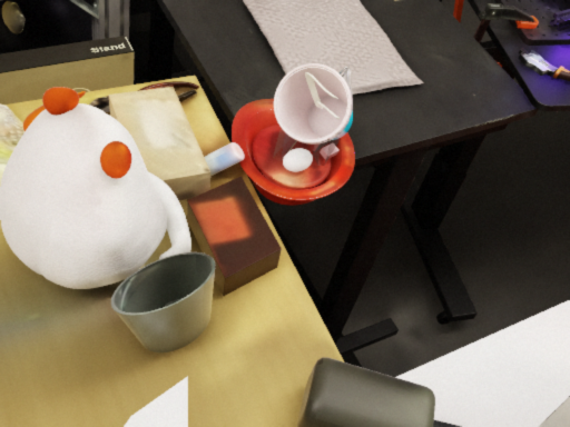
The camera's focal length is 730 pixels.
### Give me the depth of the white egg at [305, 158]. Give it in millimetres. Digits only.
953

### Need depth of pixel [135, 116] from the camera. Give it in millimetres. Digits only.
931

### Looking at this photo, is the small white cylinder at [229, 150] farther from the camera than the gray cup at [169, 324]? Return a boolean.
True

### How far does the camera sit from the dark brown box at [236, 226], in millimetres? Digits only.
844

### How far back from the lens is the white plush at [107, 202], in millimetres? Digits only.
688

